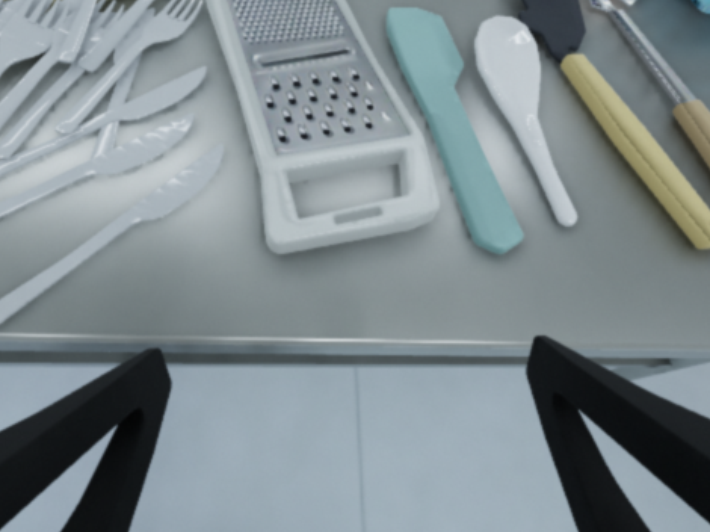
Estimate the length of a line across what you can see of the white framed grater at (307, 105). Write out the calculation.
Real span ≈ 11.0 cm
Endpoints: (244, 121), (391, 84)
Span in the image = √((391 - 244)² + (121 - 84)²) = 152 px
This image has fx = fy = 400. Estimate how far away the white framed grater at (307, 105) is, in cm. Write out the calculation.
Distance = focal length × real span / span in the image = 400 × 11.0 / 152 = 28.9 cm
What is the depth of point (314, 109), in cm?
28.0
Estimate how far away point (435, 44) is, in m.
0.34
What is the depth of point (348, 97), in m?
0.29
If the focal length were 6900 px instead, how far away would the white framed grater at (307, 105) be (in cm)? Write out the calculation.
Distance = focal length × real span / span in the image = 6900 × 11.0 / 152 = 499.3 cm
